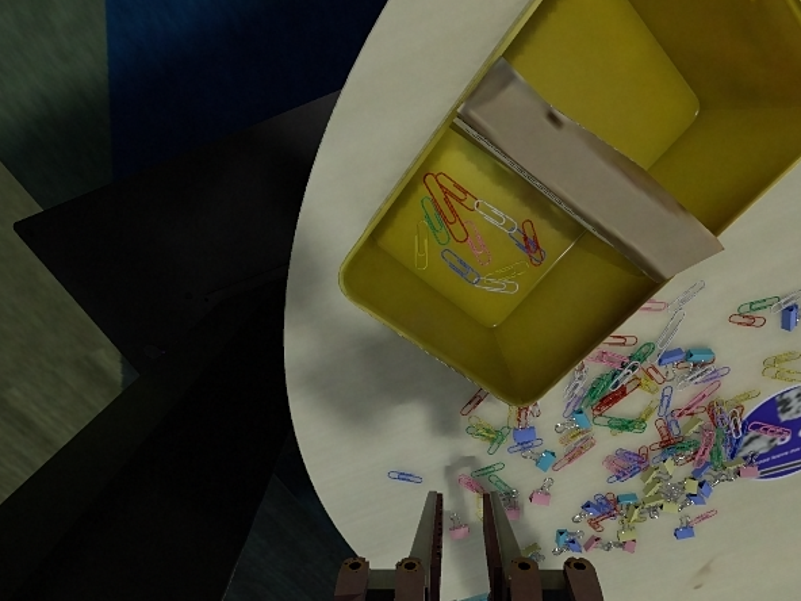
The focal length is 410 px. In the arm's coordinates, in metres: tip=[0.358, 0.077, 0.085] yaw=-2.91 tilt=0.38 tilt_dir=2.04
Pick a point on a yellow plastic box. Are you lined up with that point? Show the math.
Yellow plastic box: pixel (673, 77)
Spot straight below the gripper: (442, 362)
Offset right in the image ≈ 0.141 m
Offset up in the image ≈ 0.191 m
Image right, in the arm's axes = (cos(yaw), sin(yaw)) = (cos(-2.91), sin(-2.91)) = (-0.973, -0.230)
Image up, in the arm's axes = (-sin(yaw), cos(yaw)) = (0.230, -0.973)
Move = offset right × image right + offset up × image up = 0.141 × (-0.973, -0.230) + 0.191 × (0.230, -0.973) = (-0.093, -0.218) m
New position = tip + move = (0.358, 0.077) + (-0.093, -0.218) = (0.265, -0.141) m
Distance to move = √((-0.093)² + (-0.218)²) = 0.237 m
Lined up (within 0.02 m)? 0.237 ≥ 0.02, so no
